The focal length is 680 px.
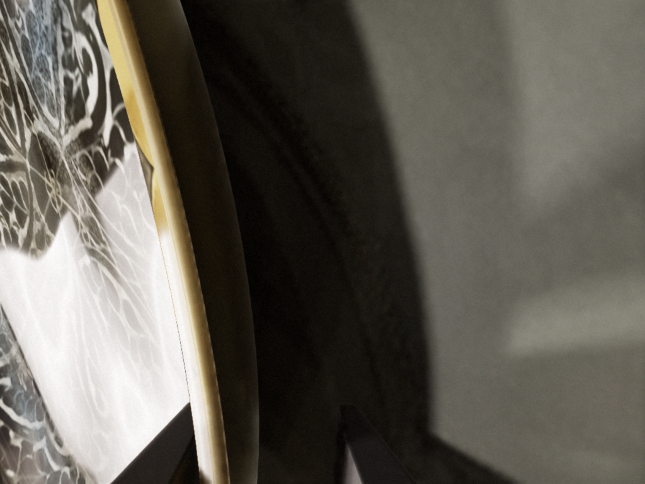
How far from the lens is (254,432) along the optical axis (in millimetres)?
105

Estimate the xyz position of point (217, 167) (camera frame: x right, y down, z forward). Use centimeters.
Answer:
(-1.4, -1.0, 9.3)

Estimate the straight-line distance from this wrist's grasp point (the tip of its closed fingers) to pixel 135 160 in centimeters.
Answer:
6.8

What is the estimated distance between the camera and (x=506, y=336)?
0.094 meters

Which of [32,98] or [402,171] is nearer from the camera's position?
[402,171]

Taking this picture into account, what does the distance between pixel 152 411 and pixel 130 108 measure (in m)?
0.123

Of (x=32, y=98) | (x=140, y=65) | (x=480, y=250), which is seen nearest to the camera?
(x=140, y=65)

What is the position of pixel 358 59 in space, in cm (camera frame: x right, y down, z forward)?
(0.5, -2.7, 10.2)

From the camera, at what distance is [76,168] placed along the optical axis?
0.181 m

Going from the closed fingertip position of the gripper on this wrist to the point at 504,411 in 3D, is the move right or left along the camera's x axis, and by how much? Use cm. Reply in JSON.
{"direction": "right", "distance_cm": 3.5}

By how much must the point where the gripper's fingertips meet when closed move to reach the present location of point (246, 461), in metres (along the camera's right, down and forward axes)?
(-0.003, 0.001, -0.014)

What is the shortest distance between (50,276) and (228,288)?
0.152m

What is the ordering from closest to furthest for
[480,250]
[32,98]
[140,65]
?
[140,65] < [480,250] < [32,98]

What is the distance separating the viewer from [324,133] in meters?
0.111

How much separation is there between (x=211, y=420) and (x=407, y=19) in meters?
0.059

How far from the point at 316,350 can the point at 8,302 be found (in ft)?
0.572

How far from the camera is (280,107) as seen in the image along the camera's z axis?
12.3 cm

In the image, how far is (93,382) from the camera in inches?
8.45

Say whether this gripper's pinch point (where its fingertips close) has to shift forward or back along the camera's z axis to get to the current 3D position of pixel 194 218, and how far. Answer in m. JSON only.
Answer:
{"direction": "back", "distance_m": 0.031}

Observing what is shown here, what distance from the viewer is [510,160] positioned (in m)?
0.086

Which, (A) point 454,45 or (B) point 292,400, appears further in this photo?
(B) point 292,400

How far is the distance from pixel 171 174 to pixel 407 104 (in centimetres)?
3.9

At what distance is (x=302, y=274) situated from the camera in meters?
0.138

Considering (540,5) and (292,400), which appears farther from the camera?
(292,400)

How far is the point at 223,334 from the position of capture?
9.2cm

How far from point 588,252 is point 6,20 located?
0.173 m

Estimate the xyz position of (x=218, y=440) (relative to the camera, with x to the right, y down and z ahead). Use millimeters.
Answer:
(-13, 24, 81)
